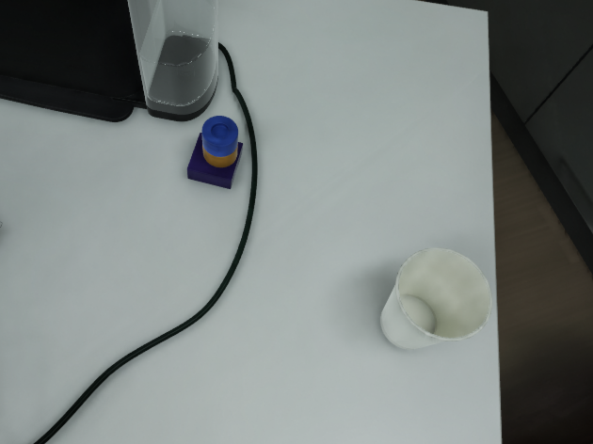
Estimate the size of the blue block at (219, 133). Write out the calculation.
Actual size: about 4.5 cm
Edges: (219, 115), (219, 156)
Size in the image = 156 - 115 = 41 px
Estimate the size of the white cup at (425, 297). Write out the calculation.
Actual size: about 10.0 cm
Edges: (385, 305), (489, 285)
Size in the image = sqrt((489 - 385)^2 + (305 - 285)^2) = 106 px
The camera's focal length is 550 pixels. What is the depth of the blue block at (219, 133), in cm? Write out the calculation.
Distance = focal length * actual size / size in the image = 550 * 4.5 / 41 = 60.4 cm
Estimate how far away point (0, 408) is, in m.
0.544
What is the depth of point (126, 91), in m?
0.664
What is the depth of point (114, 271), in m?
0.605
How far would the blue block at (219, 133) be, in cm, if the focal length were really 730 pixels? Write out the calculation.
Distance = focal length * actual size / size in the image = 730 * 4.5 / 41 = 80.1 cm
